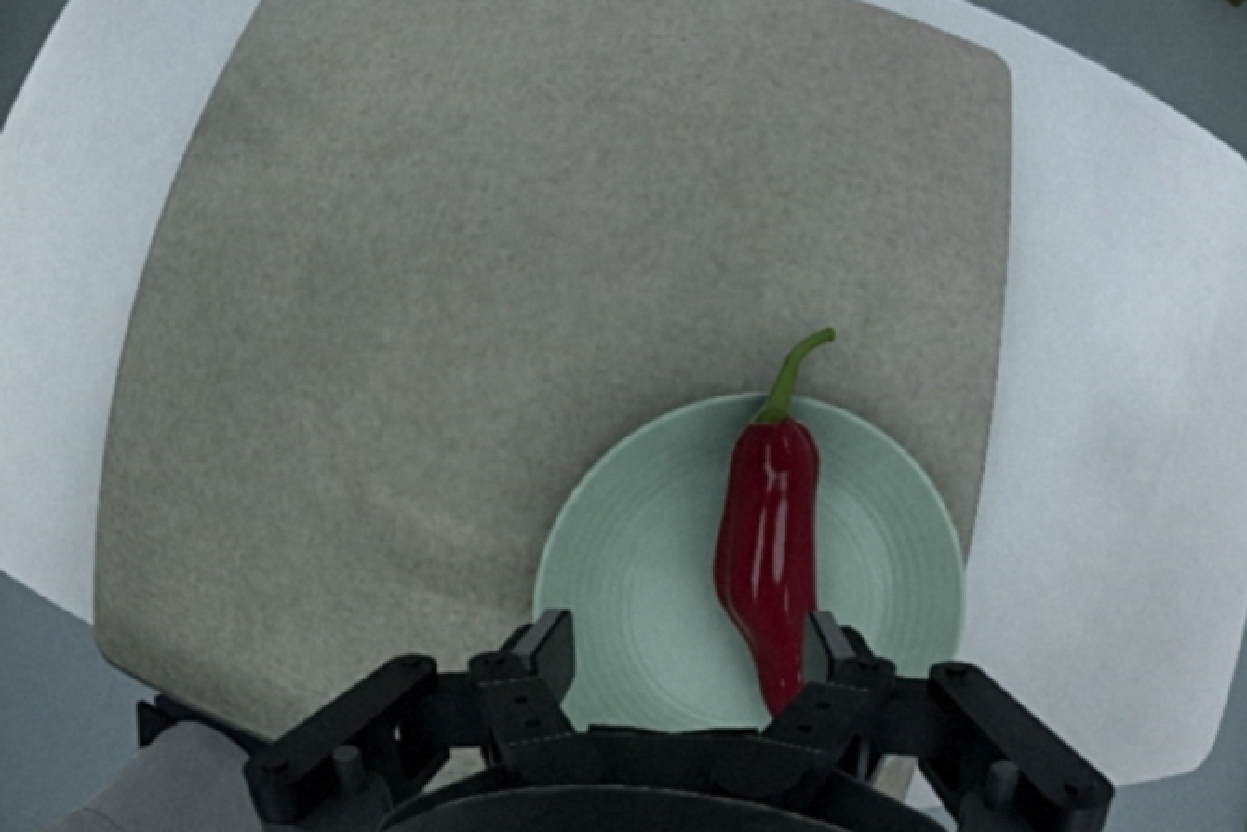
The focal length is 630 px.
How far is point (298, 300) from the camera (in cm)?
26.8
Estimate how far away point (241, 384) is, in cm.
26.0
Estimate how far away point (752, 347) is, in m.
0.298
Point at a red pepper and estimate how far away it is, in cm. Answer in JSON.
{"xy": [769, 449], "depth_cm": 24.1}
